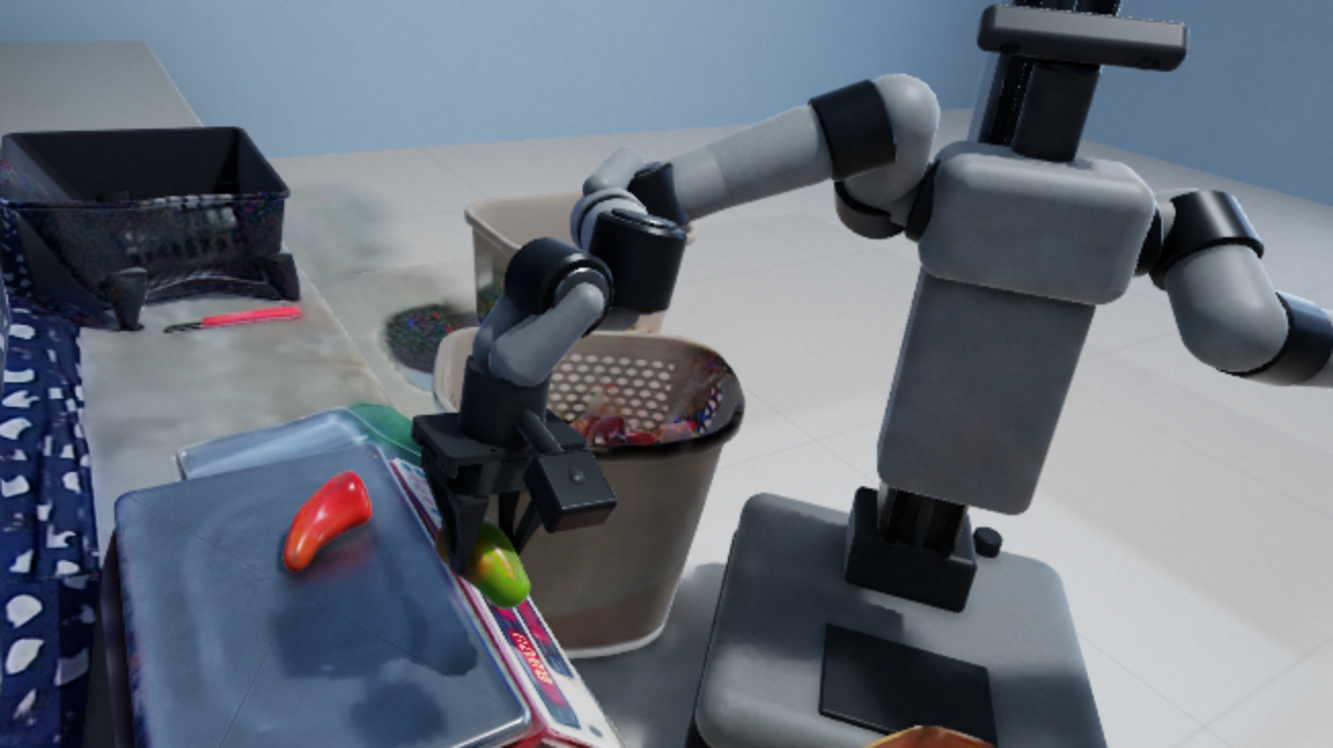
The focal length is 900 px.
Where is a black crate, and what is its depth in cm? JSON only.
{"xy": [119, 199], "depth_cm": 150.8}
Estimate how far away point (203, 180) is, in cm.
159.4
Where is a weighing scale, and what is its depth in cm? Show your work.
Location: (346, 665)
Endpoints: (130, 683), (476, 613)
Apparent size = sqrt((476 - 130)**2 + (683 - 613)**2) = 353 px
Actual size ~ 23.1 cm
Depth = focal length * actual size / apparent size = 900 * 23.1 / 353 = 58.9 cm
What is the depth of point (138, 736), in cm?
55.2
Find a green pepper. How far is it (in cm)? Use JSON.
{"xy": [485, 567], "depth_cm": 59.3}
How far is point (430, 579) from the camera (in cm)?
69.1
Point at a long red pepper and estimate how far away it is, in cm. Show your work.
Location: (307, 530)
Endpoints: (284, 547), (365, 488)
Apparent size = sqrt((365 - 284)**2 + (547 - 488)**2) = 100 px
Actual size ~ 7.6 cm
Depth = focal length * actual size / apparent size = 900 * 7.6 / 100 = 68.4 cm
